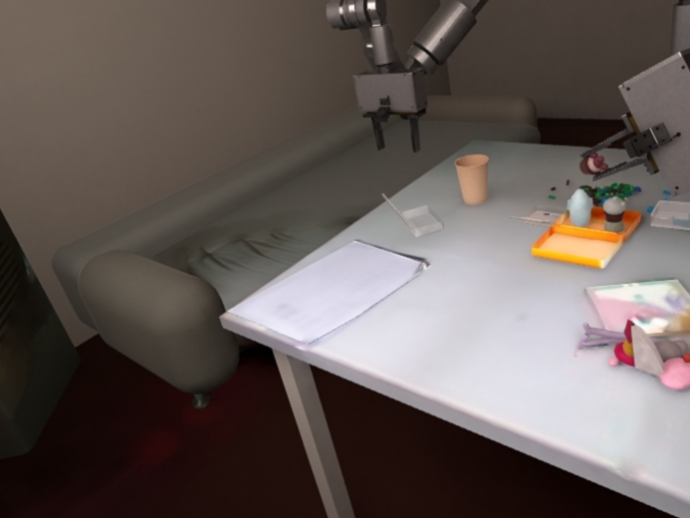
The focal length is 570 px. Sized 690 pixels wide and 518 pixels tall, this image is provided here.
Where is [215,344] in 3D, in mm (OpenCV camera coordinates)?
(-388, 255, 1719)

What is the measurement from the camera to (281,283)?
1.115 meters

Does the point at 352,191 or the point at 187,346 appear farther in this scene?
the point at 352,191

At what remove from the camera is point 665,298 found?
828mm

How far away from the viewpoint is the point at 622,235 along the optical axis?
0.982 meters

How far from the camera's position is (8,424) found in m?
1.928

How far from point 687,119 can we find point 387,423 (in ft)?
4.216

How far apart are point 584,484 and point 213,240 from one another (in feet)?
5.004

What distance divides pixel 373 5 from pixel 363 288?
0.587m

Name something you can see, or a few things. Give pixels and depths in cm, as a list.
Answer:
- orange rectangular container (604,245): 99.4 cm
- beige paper cup (472,190): 123.1 cm
- flat pastel rectangle (661,305): 81.7 cm

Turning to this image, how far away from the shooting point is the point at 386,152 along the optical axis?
2744 millimetres

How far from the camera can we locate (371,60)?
1.299 m

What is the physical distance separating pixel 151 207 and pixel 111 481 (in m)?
1.115

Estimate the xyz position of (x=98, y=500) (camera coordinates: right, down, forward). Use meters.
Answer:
(-0.740, 0.724, 1.727)

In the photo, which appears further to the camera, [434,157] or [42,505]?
[434,157]

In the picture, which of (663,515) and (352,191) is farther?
(352,191)

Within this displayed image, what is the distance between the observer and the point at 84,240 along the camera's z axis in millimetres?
2247

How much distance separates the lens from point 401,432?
1707 millimetres
